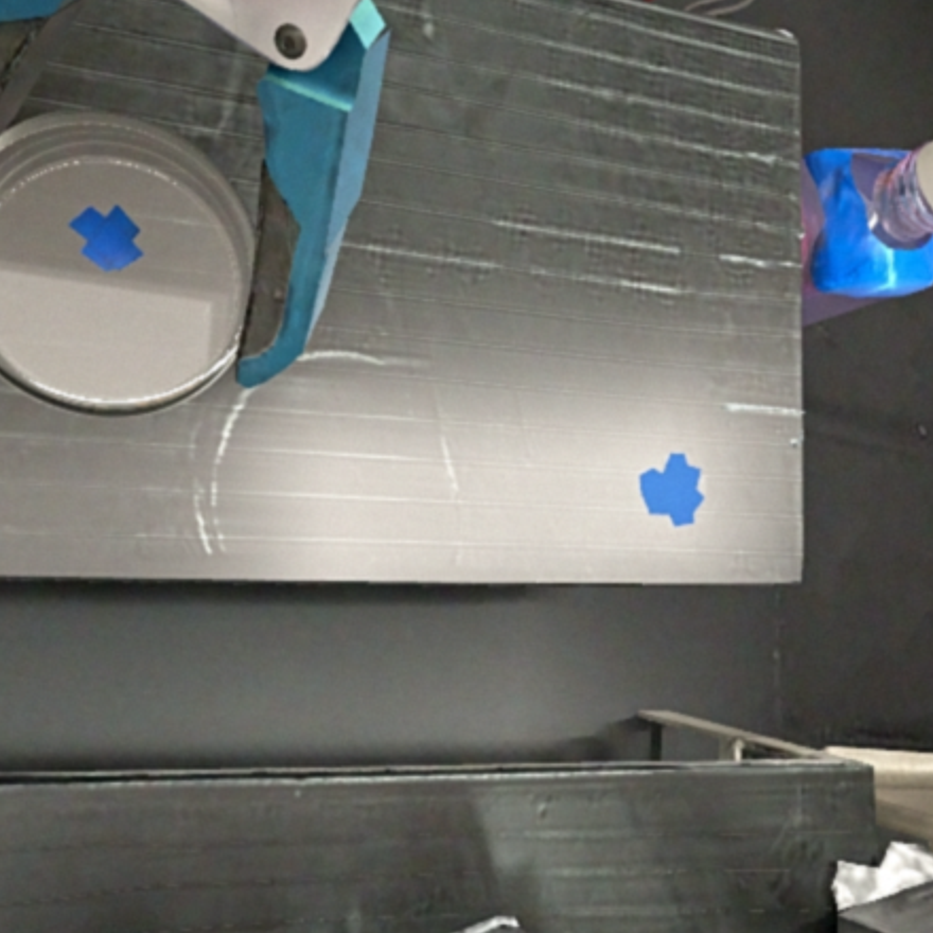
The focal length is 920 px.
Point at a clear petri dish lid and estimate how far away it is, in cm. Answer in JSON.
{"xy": [160, 259], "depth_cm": 28.3}
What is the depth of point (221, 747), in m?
0.467
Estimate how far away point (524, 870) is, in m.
0.351
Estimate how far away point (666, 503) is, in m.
0.379
